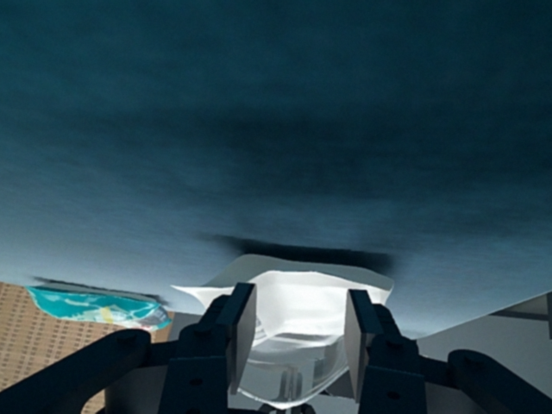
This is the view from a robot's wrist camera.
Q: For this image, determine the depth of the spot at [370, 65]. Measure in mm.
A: 61mm
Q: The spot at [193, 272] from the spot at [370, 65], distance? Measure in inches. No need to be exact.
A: 10in
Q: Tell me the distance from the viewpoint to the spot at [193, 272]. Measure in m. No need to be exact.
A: 0.30m
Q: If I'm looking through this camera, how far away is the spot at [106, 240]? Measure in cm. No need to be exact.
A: 22cm
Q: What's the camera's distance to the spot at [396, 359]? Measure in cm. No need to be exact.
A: 10cm
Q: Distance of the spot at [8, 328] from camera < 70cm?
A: No
